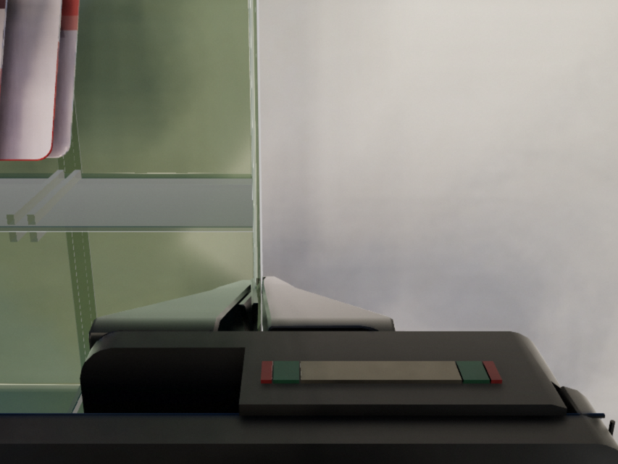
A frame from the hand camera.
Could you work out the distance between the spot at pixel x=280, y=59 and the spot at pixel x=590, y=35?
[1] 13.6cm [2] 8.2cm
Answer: [2]
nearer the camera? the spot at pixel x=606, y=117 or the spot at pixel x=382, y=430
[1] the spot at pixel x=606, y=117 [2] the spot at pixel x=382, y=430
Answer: [2]
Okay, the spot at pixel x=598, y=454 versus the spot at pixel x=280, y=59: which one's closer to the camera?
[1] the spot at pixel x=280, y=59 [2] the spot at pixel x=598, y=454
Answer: [2]
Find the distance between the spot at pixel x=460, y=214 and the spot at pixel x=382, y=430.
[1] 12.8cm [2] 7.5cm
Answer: [1]
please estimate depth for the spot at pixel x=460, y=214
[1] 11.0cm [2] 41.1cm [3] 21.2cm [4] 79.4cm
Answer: [3]
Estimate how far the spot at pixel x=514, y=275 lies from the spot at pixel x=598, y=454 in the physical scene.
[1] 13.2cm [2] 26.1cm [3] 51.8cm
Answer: [1]
